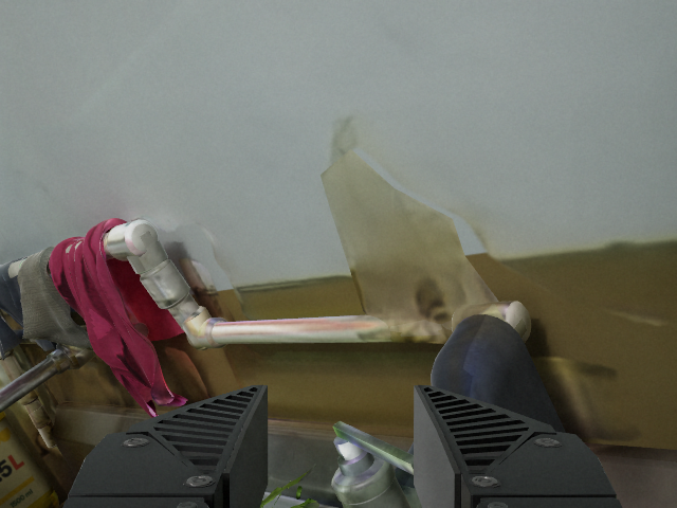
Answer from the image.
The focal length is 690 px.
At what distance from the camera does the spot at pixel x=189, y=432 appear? 14.8 centimeters.
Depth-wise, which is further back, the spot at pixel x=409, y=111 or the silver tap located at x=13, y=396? The silver tap located at x=13, y=396.
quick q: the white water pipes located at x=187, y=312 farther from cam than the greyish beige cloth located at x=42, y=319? Nope.
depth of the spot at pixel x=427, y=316 44.2 centimeters.
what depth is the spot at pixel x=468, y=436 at 14.6 centimeters.
